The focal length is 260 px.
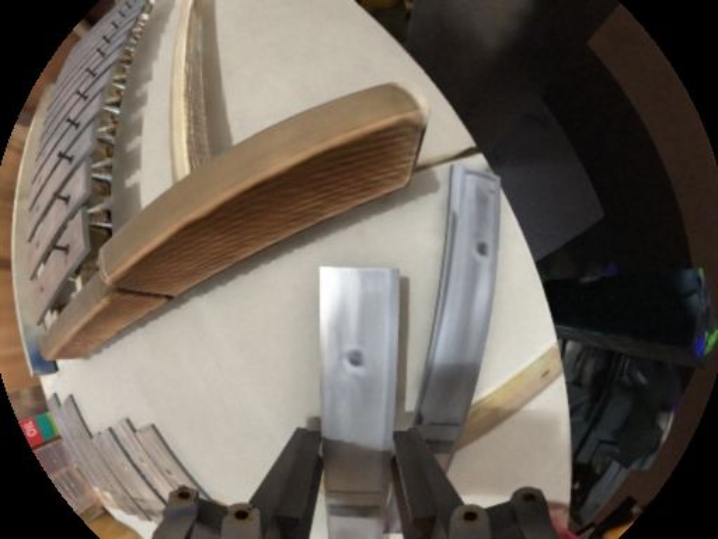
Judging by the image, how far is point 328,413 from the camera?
0.10 m

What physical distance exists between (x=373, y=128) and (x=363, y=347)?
8.2 cm

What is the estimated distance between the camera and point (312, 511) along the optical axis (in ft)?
0.21

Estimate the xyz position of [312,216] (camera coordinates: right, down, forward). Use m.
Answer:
(-0.022, -0.024, 0.116)

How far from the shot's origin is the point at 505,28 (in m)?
0.11

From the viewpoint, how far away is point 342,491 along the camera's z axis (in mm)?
97

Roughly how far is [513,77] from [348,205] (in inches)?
8.95

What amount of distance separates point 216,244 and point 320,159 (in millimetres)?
59

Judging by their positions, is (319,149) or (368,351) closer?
(319,149)

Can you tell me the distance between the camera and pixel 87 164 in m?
0.09

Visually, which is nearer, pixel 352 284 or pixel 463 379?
pixel 352 284

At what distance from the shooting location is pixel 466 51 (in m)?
0.16

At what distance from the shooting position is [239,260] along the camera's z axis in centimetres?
12.5

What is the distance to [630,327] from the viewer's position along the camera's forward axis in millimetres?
304

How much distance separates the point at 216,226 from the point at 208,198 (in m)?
0.02

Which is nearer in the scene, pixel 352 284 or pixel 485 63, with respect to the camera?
pixel 352 284

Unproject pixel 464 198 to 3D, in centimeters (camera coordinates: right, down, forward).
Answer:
(6.0, -4.0, 13.4)
